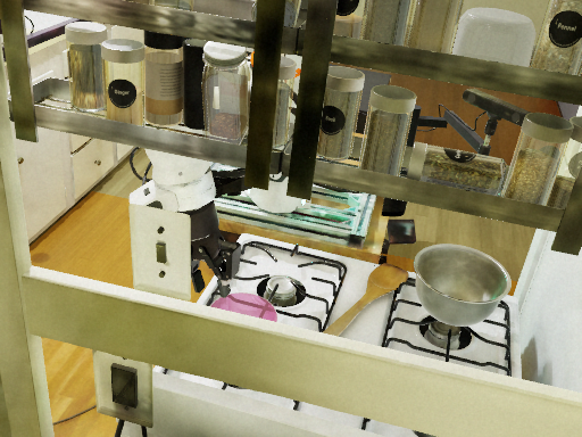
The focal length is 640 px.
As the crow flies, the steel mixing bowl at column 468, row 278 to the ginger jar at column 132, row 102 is 81.6 cm.
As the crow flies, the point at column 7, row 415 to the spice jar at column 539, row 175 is 80.7 cm.
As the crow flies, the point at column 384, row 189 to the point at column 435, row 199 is 5.1 cm.
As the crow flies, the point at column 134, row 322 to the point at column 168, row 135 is 26.1 cm.
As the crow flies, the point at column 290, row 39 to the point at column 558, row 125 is 25.6 cm.
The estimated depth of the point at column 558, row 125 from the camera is 58.3 cm.
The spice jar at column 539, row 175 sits 59.7 cm from the camera.
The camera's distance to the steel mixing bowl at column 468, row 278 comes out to 126.0 cm.
